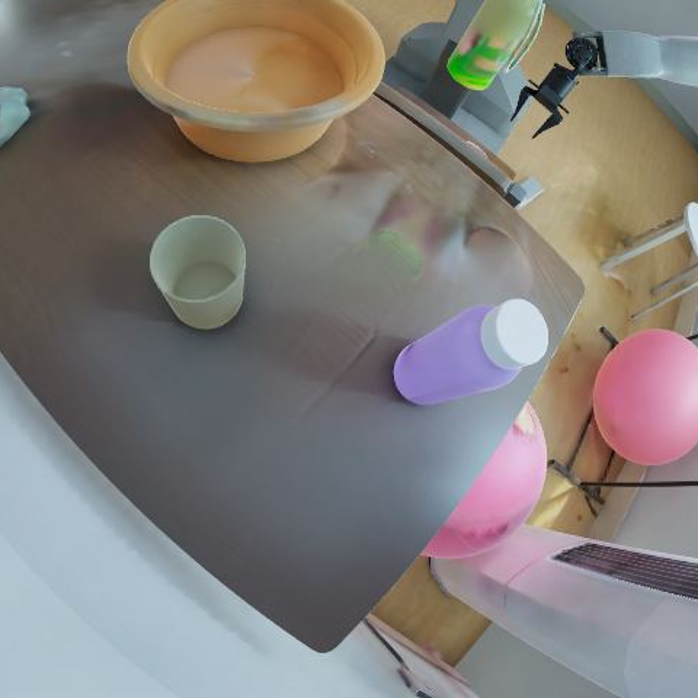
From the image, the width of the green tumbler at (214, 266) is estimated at 8.0 centimeters.
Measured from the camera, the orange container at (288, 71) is 46.6 centimeters away.
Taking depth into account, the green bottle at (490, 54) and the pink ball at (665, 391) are 108.3 centimeters apart.
